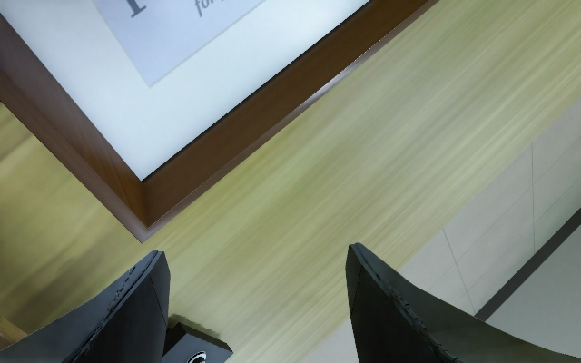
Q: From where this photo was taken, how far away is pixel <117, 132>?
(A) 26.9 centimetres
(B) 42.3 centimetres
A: (A)
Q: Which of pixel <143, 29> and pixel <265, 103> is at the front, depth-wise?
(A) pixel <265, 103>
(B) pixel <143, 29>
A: (B)
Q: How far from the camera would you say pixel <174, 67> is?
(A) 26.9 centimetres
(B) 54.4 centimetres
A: (A)
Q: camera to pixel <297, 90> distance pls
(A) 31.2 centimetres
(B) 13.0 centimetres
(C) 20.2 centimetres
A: (A)
